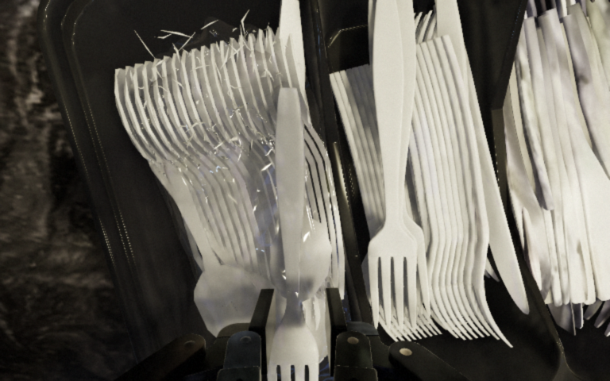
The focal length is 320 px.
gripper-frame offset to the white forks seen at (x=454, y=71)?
Measured from the fingertips in the tool frame, the white forks seen at (x=454, y=71) lie 0.077 meters right, 0.117 meters up and 0.013 meters forward.
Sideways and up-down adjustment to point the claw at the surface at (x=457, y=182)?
0.087 meters right and 0.060 meters up in the gripper's own frame.
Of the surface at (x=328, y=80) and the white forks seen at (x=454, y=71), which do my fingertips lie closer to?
That would be the surface at (x=328, y=80).
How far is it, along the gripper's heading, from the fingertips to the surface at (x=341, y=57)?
That'd be 0.058 meters.
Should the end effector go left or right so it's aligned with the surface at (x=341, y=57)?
Right, no doubt.
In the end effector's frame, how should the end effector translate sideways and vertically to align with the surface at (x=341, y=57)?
The alignment correction needed for the surface at (x=341, y=57) in the tool frame is 0.026 meters right and 0.134 meters up.
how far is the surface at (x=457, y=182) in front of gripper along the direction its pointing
The surface at (x=457, y=182): 0.025 meters.
